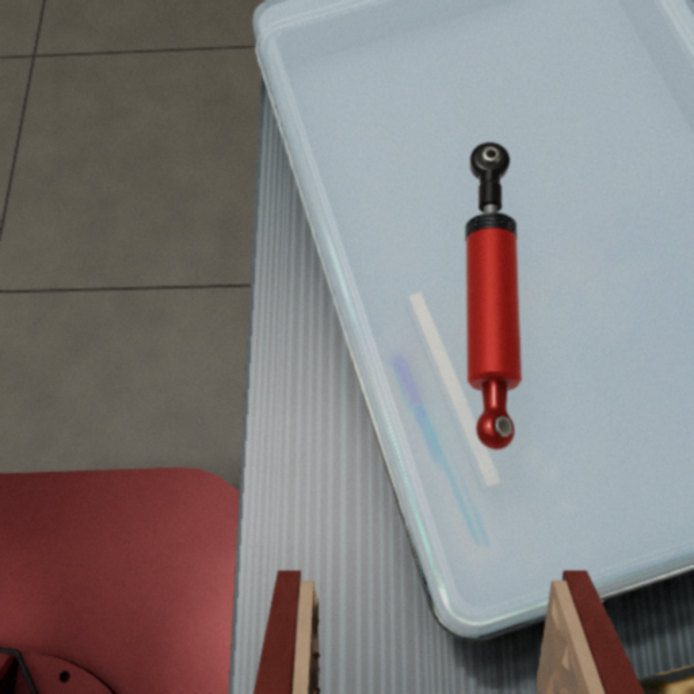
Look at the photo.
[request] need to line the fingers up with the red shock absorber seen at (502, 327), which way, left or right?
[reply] Right
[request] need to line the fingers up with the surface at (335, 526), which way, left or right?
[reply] Left
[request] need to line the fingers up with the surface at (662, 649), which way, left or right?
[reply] Right
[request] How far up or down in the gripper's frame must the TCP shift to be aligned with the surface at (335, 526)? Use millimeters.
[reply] Down by 38 mm
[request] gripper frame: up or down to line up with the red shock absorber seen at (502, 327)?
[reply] Up
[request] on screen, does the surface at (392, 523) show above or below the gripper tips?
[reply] Above
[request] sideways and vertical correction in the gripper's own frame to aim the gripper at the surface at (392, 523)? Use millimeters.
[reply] Left by 1 mm / down by 37 mm
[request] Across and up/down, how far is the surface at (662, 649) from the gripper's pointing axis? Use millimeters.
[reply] Right by 62 mm / down by 54 mm
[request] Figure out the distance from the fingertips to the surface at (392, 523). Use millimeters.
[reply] 82 mm
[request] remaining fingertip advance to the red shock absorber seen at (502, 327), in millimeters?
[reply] 59 mm
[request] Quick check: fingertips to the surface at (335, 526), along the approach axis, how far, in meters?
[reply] 0.074 m
